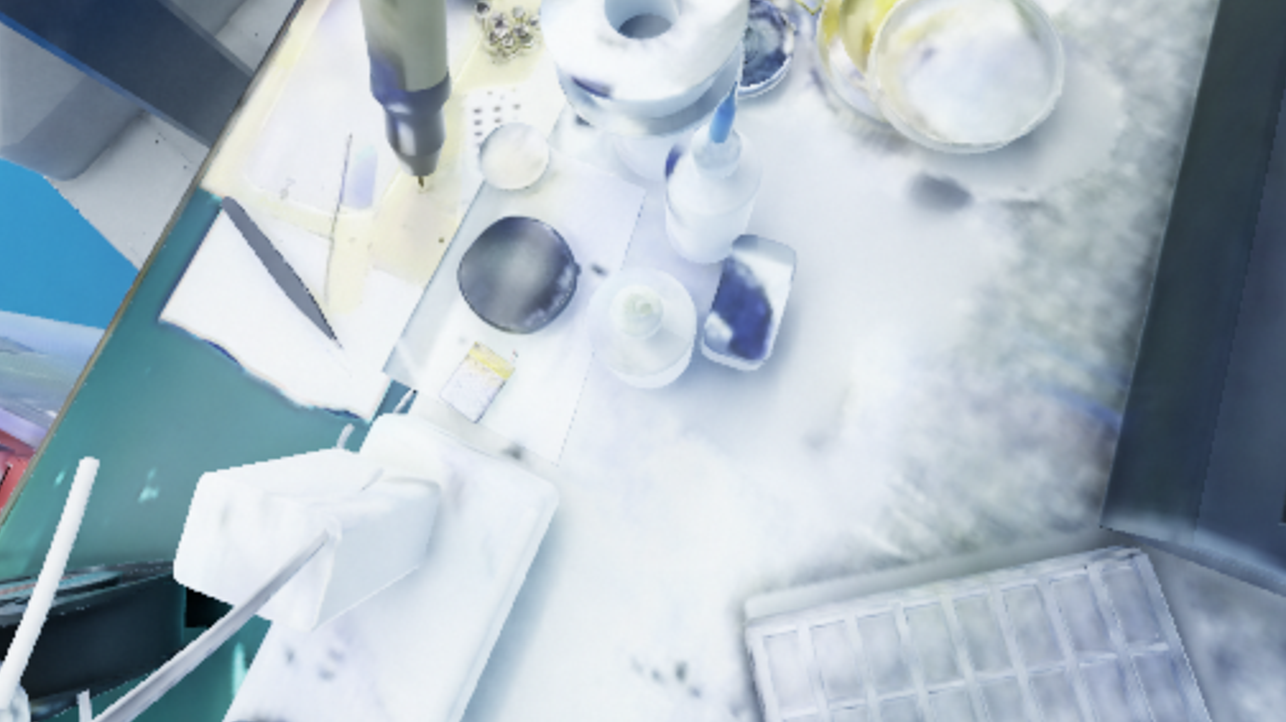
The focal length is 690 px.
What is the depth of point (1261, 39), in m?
0.25
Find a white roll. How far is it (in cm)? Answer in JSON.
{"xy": [631, 8], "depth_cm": 23.4}
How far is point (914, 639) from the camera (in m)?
0.24
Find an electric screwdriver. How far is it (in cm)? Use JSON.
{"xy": [399, 57], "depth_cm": 29.7}
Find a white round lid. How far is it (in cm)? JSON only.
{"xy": [975, 62], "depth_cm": 27.4}
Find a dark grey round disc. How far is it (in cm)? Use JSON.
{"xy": [519, 276], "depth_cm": 28.2}
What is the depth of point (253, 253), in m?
0.39
